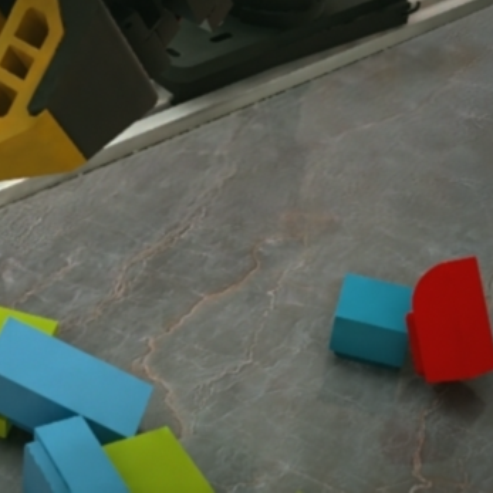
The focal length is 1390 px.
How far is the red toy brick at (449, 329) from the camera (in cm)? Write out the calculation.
True span ~ 4.6 cm
Edge pixels: (436, 265), (459, 379)
Apparent span = sqrt((459 - 436)**2 + (379 - 265)**2) = 116 px
Distance from the camera = focal length * true span / apparent span = 1390 * 4.6 / 116 = 55.1 cm
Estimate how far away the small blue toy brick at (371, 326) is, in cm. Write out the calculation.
True span ~ 3.7 cm
Edge pixels: (363, 363), (382, 281)
Apparent span = sqrt((382 - 363)**2 + (363 - 281)**2) = 84 px
Distance from the camera = focal length * true span / apparent span = 1390 * 3.7 / 84 = 61.2 cm
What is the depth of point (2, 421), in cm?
54.1
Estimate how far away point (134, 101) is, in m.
0.426
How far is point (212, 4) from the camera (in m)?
0.420
